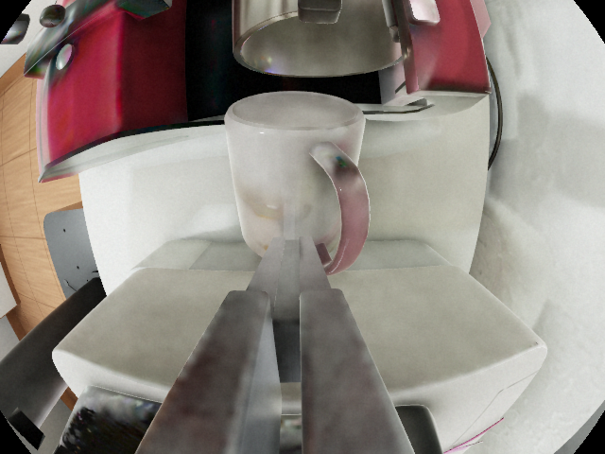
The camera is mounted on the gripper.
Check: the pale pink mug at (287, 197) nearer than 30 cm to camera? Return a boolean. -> True
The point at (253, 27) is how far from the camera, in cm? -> About 7.4 cm from the camera.
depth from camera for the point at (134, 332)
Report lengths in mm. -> I'd estimate 99 mm.
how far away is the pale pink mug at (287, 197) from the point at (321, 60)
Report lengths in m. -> I'd say 0.106 m.
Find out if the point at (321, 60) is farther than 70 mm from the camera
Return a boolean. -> True
